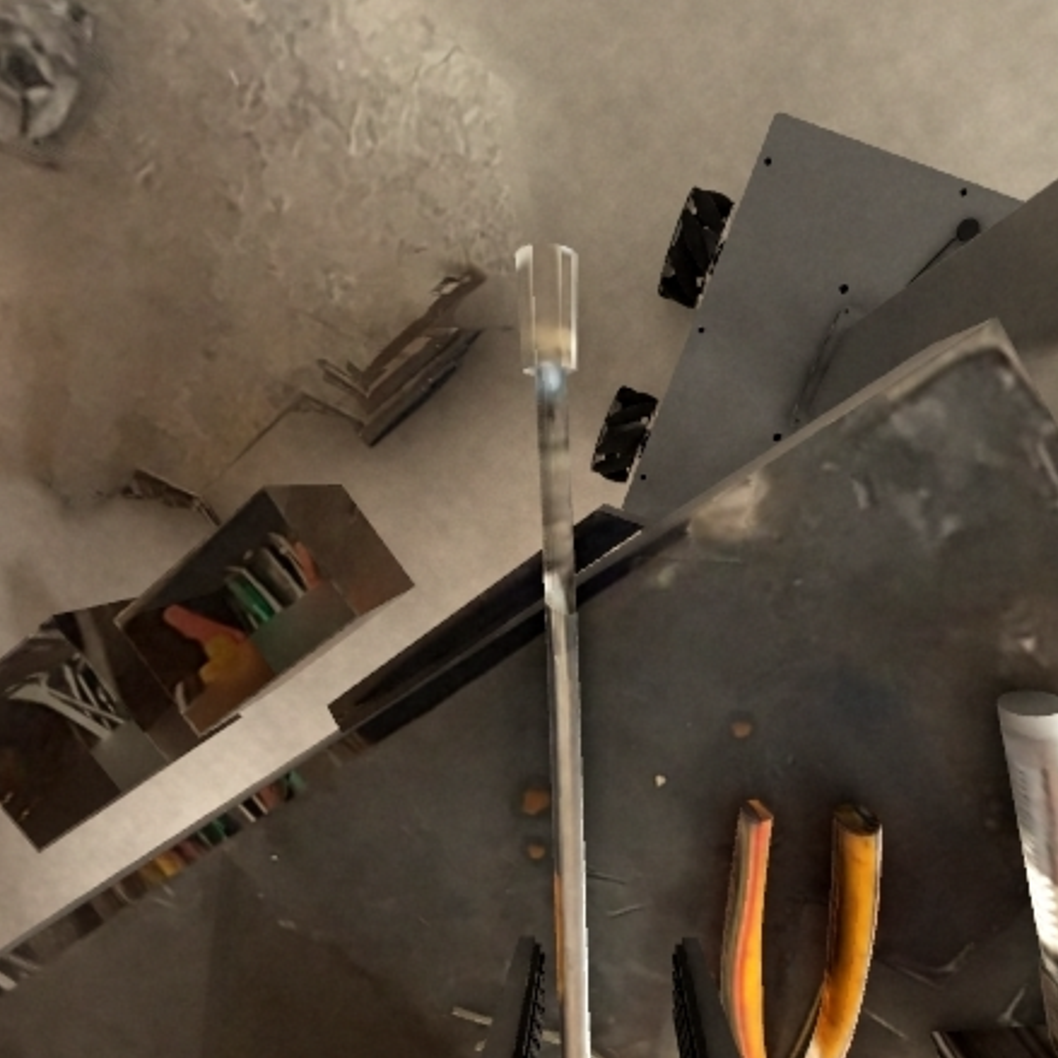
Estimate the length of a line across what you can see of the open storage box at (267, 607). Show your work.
Real span ≈ 14.0 cm
Endpoints: (212, 532), (309, 664)
Apparent span = √((309 − 212)² + (664 − 532)²) = 164 px
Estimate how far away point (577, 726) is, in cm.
19.3
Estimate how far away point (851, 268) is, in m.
0.70
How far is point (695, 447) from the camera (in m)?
0.77
